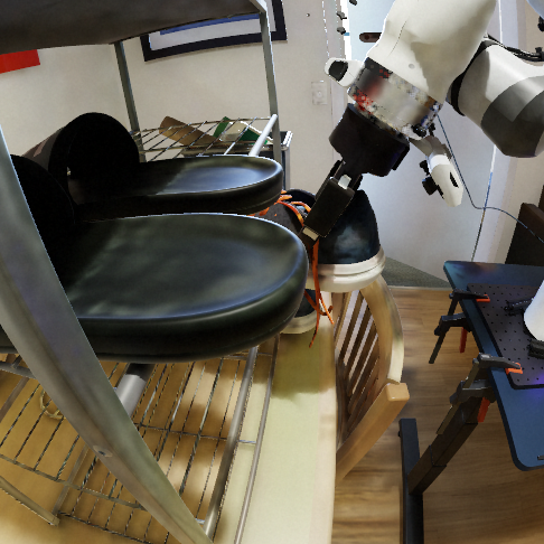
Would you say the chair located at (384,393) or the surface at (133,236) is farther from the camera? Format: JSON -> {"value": "chair located at (384,393)"}
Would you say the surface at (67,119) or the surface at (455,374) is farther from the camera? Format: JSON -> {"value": "surface at (455,374)"}
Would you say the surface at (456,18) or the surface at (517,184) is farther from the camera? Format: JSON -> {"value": "surface at (517,184)"}
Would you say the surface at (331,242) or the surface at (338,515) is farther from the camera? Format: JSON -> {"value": "surface at (338,515)"}
